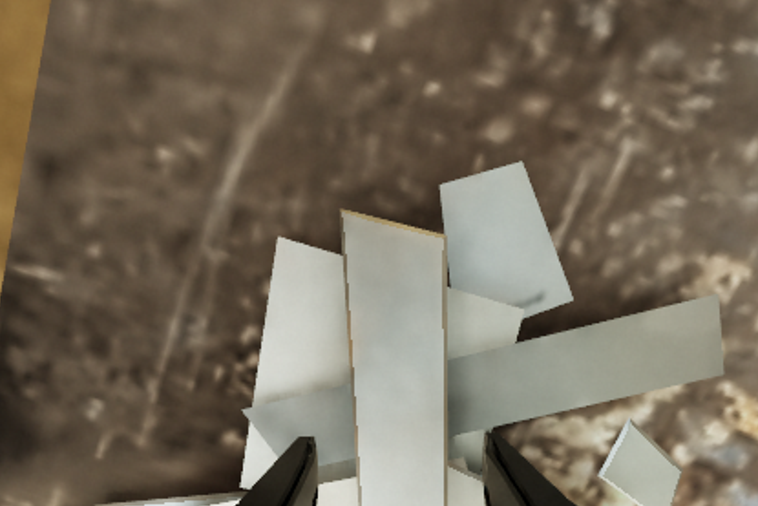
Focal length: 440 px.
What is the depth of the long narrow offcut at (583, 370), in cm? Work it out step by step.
Real size ≈ 2.4 cm
Opposite edges: (574, 328), (591, 404)
Size in the image = √((591 - 574)² + (404 - 328)²) = 78 px
Depth = focal length · real size / size in the image = 440 · 2.4 / 78 = 13.5 cm
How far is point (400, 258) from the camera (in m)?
0.122
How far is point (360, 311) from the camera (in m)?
0.125
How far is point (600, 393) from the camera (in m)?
0.129
